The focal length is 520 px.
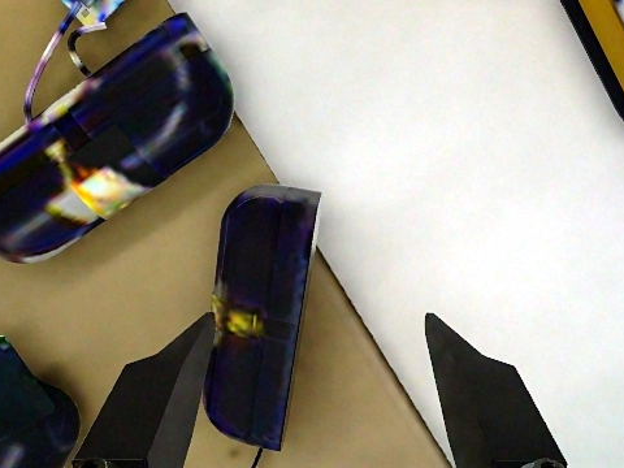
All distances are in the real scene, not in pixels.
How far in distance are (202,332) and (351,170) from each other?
0.277ft

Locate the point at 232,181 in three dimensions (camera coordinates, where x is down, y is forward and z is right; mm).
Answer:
(-19, 183, -28)

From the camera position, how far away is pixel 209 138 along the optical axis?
17.0 cm

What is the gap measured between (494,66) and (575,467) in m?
0.17

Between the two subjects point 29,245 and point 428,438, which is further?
point 428,438

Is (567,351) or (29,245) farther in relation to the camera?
(567,351)

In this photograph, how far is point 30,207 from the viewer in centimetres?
17.3

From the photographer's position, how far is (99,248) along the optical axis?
0.19 m

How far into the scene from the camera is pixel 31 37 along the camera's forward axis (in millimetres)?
172

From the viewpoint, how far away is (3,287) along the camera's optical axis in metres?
0.20

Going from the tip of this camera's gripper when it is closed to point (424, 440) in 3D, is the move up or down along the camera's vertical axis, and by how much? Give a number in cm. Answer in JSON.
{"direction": "down", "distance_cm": 6.0}

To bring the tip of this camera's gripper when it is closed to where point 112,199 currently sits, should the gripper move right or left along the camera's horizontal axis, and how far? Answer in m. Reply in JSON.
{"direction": "left", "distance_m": 0.069}

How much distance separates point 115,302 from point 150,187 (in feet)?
0.16

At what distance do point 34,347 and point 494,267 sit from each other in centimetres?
17.9

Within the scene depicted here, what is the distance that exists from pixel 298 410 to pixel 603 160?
148 millimetres

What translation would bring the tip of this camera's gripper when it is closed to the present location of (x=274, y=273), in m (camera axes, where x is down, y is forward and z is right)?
(-0.010, 0.028, -0.015)

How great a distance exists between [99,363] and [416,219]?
0.13 metres

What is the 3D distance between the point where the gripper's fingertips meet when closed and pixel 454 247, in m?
0.07

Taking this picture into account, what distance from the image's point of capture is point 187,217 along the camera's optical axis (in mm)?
187

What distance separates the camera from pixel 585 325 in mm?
199

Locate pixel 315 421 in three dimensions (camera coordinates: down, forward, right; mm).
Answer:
(75, 207, 1)

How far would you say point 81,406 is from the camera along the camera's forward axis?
0.678ft

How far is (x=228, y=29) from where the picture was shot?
6.87 inches

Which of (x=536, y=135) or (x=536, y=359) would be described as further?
(x=536, y=359)

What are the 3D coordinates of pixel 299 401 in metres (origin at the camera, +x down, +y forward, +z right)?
(0.066, 0.205, -0.005)
